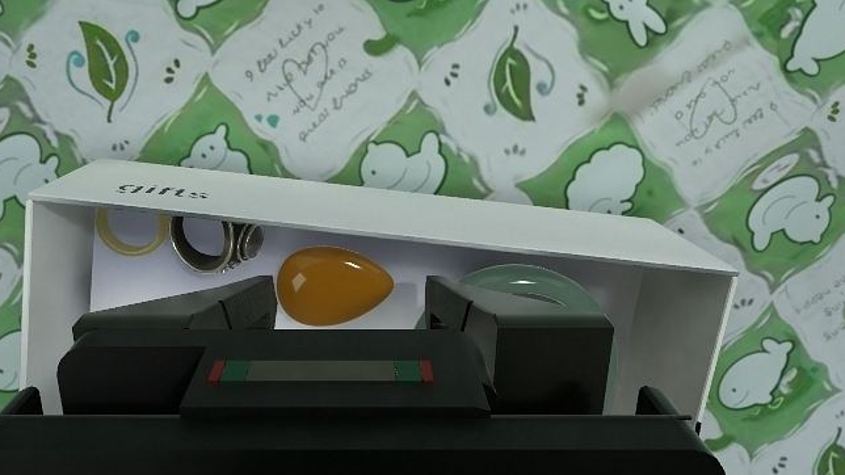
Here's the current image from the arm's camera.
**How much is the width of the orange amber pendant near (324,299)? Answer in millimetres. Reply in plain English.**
A gripper closing on the orange amber pendant near (324,299) needs an opening of about 26 millimetres.

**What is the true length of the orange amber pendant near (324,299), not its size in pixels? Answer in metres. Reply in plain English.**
Tip to tip, the orange amber pendant near (324,299) measures about 0.038 metres.

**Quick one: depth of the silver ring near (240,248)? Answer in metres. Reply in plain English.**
From the viewpoint of this photo, the silver ring near (240,248) is 0.171 metres away.

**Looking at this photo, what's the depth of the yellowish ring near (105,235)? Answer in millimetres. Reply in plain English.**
The camera sees the yellowish ring near (105,235) at a depth of 178 millimetres.

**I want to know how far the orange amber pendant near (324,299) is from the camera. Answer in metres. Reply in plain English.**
The camera sees the orange amber pendant near (324,299) at a depth of 0.180 metres.

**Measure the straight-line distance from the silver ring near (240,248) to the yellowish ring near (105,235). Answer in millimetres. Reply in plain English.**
The distance separating the silver ring near (240,248) and the yellowish ring near (105,235) is roughly 45 millimetres.

